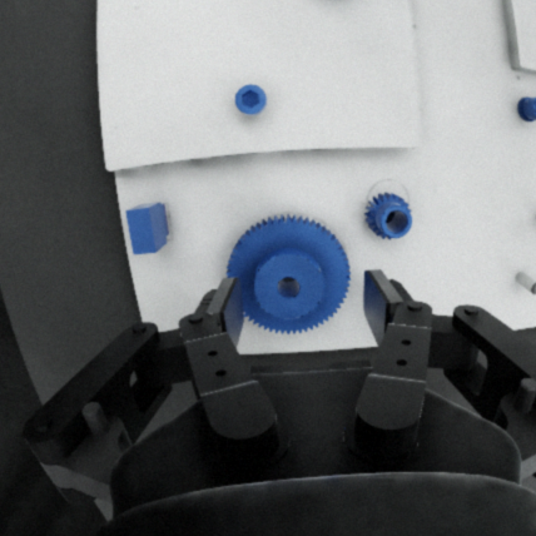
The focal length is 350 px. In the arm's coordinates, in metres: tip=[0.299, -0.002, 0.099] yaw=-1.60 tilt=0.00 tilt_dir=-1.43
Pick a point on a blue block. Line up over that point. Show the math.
Blue block: at (149, 234)
Spot straight below the gripper: (302, 286)
Gap right in the image ~ -0.068 m
Gap up in the image ~ 0.031 m
Image right, in the arm's axes = (cos(yaw), sin(yaw)) = (cos(-1.60), sin(-1.60)) = (-0.029, -1.000)
Image up, in the arm's axes = (-sin(yaw), cos(yaw)) = (1.000, -0.029)
Move = gap right * image right + gap up * image up = -0.068 * (-0.029, -1.000) + 0.031 * (1.000, -0.029) = (0.033, 0.067) m
Target = tip + move = (0.299, -0.002) + (0.033, 0.067) = (0.332, 0.065) m
Distance to move = sqrt(0.033**2 + 0.067**2) = 0.075 m
Lined up already (within 0.02 m)? 0.075 >= 0.02, so no
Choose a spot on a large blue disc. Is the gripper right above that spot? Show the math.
Large blue disc: at (262, 267)
Spot straight below the gripper: (302, 286)
Gap right in the image ~ -0.018 m
Gap up in the image ~ 0.010 m
Image right, in the arm's axes = (cos(yaw), sin(yaw)) = (cos(-1.60), sin(-1.60)) = (-0.029, -1.000)
Image up, in the arm's axes = (-sin(yaw), cos(yaw)) = (1.000, -0.029)
Move = gap right * image right + gap up * image up = -0.018 * (-0.029, -1.000) + 0.010 * (1.000, -0.029) = (0.011, 0.018) m
Target = tip + move = (0.299, -0.002) + (0.011, 0.018) = (0.310, 0.016) m
Distance to move = sqrt(0.011**2 + 0.018**2) = 0.021 m
Lined up (within 0.02 m)? 0.021 >= 0.02, so no
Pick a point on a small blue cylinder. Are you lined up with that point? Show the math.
Small blue cylinder: at (390, 203)
Spot straight below the gripper: (302, 286)
Gap right in the image ~ 0.043 m
Gap up in the image ~ 0.036 m
Image right, in the arm's axes = (cos(yaw), sin(yaw)) = (cos(-1.60), sin(-1.60)) = (-0.029, -1.000)
Image up, in the arm's axes = (-sin(yaw), cos(yaw)) = (1.000, -0.029)
Move = gap right * image right + gap up * image up = 0.043 * (-0.029, -1.000) + 0.036 * (1.000, -0.029) = (0.035, -0.044) m
Target = tip + move = (0.299, -0.002) + (0.035, -0.044) = (0.334, -0.046) m
Distance to move = sqrt(0.035**2 + (-0.044)**2) = 0.056 m
Lined up (within 0.02 m)? 0.056 >= 0.02, so no
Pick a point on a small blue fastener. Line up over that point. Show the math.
Small blue fastener: at (252, 95)
Spot straight below the gripper: (302, 286)
Gap right in the image ~ -0.017 m
Gap up in the image ~ 0.087 m
Image right, in the arm's axes = (cos(yaw), sin(yaw)) = (cos(-1.60), sin(-1.60)) = (-0.029, -1.000)
Image up, in the arm's axes = (-sin(yaw), cos(yaw)) = (1.000, -0.029)
Move = gap right * image right + gap up * image up = -0.017 * (-0.029, -1.000) + 0.087 * (1.000, -0.029) = (0.087, 0.014) m
Target = tip + move = (0.299, -0.002) + (0.087, 0.014) = (0.386, 0.012) m
Distance to move = sqrt(0.087**2 + 0.014**2) = 0.088 m
Lined up already (within 0.02 m)? 0.088 >= 0.02, so no
